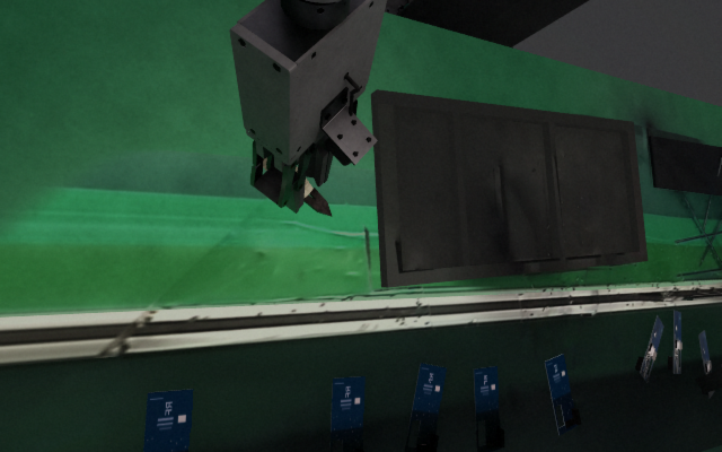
**Question:** What is the depth value of the blue board located at [486, 389]?
Options: 297 millimetres | 551 millimetres
**Answer:** 551 millimetres

**Question:** What's the camera's distance to the dark grey tray located at [536, 202]?
Options: 1496 millimetres | 2325 millimetres | 620 millimetres | 963 millimetres
**Answer:** 620 millimetres

**Question:** Tell me if the metal rail located at [253, 330] is farther away than the circuit board located at [642, 363].
Options: No | Yes
**Answer:** No

